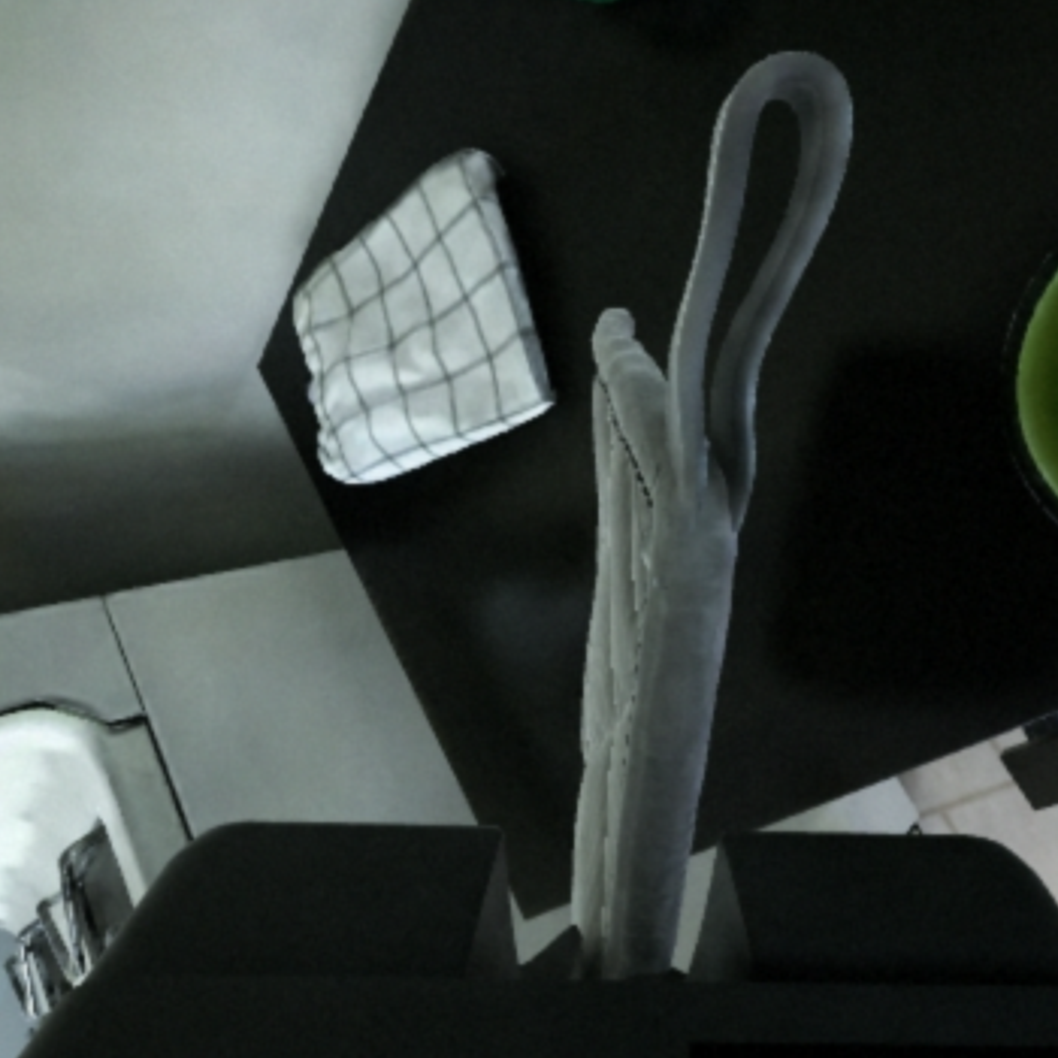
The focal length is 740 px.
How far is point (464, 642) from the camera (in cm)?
51.3
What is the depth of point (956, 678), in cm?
29.9
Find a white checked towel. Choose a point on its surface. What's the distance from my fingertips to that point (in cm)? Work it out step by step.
Where the fingertips would meet: at (593, 944), depth ~ 14.5 cm
White checked towel: at (451, 312), depth ~ 44.3 cm
Ahead = object depth - fingertip depth = 44.3 - 14.5 = 29.8 cm
Right of the fingertips ~ -9.8 cm
Down from the fingertips ~ -21.6 cm
Straight-line distance = sqrt(ahead**2 + right**2 + down**2) = sqrt(29.8**2 + (-9.8)**2 + (-21.6)**2) = 38.1 cm
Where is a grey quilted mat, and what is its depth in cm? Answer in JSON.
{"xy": [630, 866], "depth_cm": 9.4}
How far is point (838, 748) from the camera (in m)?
0.339
